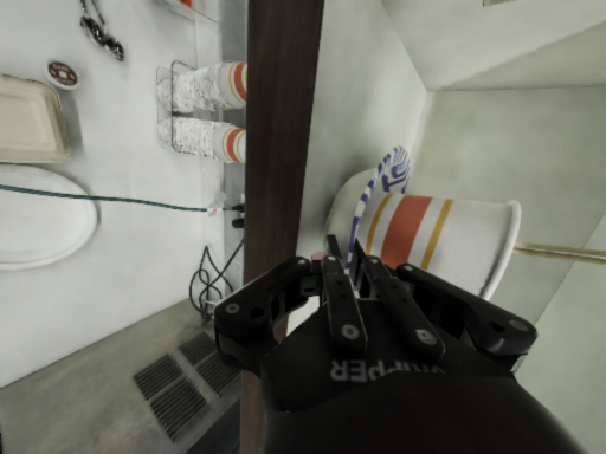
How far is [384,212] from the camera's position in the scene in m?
0.169

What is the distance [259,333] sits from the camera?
8.1 cm

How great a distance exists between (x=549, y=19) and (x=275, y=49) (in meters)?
0.193

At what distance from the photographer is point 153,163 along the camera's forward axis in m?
0.638

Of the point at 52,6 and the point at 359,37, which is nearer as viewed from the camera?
the point at 359,37

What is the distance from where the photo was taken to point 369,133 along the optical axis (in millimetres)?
203

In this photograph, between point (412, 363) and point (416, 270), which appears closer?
point (412, 363)

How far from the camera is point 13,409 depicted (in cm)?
48.3

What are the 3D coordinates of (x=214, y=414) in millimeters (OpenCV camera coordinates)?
(-212, 451, 518)

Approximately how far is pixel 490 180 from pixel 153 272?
0.913m

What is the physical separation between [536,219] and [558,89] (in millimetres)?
161

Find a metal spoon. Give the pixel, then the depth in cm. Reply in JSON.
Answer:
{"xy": [110, 44], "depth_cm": 49.8}

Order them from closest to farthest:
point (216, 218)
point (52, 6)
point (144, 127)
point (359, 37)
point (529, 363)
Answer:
point (359, 37), point (529, 363), point (52, 6), point (144, 127), point (216, 218)

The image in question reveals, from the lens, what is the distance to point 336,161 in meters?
0.167

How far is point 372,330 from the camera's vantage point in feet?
0.270

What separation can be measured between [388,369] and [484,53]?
0.950ft

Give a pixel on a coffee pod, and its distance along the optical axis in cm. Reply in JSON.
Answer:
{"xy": [58, 72], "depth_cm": 42.4}

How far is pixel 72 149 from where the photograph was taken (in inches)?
19.68

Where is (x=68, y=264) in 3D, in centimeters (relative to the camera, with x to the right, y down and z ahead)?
(-60.1, 9.5, 55.1)
